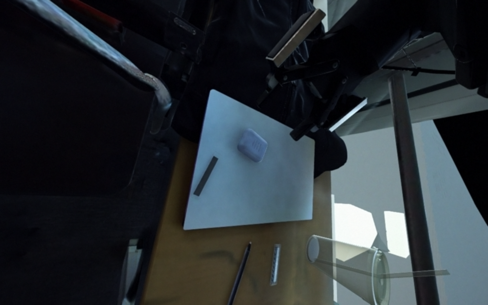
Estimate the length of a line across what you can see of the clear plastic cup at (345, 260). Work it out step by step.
Real size ≈ 8.0 cm
Edge pixels: (334, 279), (356, 245)
Apparent size = √((356 − 334)² + (279 − 245)²) = 40 px
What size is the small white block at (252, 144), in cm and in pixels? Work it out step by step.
Real size ≈ 4.0 cm
Edge pixels: (245, 155), (259, 136)
Apparent size = √((259 − 245)² + (155 − 136)²) = 24 px
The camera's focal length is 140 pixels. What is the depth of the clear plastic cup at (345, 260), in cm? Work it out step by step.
Distance from the camera = focal length × real size / apparent size = 140 × 8.0 / 40 = 28.0 cm
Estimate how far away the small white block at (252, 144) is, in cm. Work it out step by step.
Distance from the camera = focal length × real size / apparent size = 140 × 4.0 / 24 = 23.3 cm
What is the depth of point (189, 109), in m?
0.20
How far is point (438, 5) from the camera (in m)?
0.12
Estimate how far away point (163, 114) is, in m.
0.20
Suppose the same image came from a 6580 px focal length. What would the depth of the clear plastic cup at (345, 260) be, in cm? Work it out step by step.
Distance from the camera = focal length × real size / apparent size = 6580 × 8.0 / 40 = 1316.0 cm
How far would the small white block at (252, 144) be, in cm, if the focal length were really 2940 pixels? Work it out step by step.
Distance from the camera = focal length × real size / apparent size = 2940 × 4.0 / 24 = 490.0 cm
